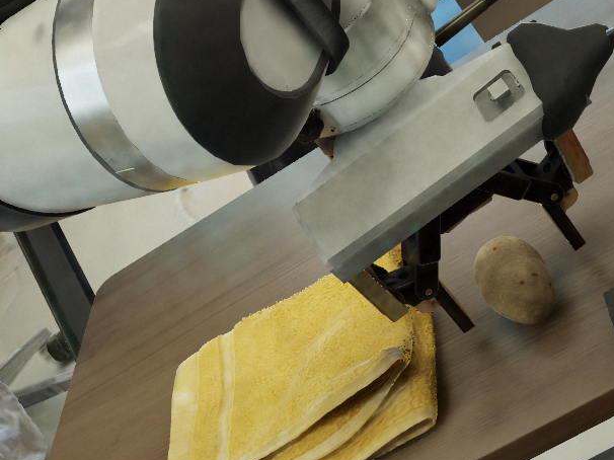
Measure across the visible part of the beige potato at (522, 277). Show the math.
True size ≈ 3.8 cm
Opposite edges: (482, 294), (547, 267)
Apparent size = √((547 − 482)² + (294 − 267)²) = 70 px
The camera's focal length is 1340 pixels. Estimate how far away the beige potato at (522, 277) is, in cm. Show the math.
Depth = focal length × true size ÷ apparent size = 1340 × 3.8 ÷ 70 = 72.7 cm
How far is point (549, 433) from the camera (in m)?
0.661
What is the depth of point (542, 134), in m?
0.568
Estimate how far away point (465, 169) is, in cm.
56.0
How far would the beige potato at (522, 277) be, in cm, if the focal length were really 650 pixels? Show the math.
Depth = focal length × true size ÷ apparent size = 650 × 3.8 ÷ 70 = 35.3 cm
